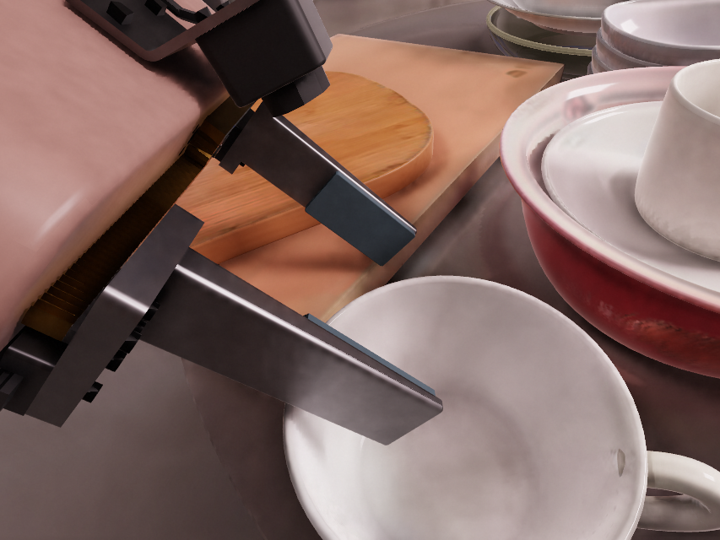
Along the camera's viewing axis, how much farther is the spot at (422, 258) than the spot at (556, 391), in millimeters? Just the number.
93

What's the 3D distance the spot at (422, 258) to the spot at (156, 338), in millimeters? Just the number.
161

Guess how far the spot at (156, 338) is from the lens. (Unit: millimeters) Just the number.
88

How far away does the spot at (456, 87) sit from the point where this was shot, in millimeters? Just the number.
327

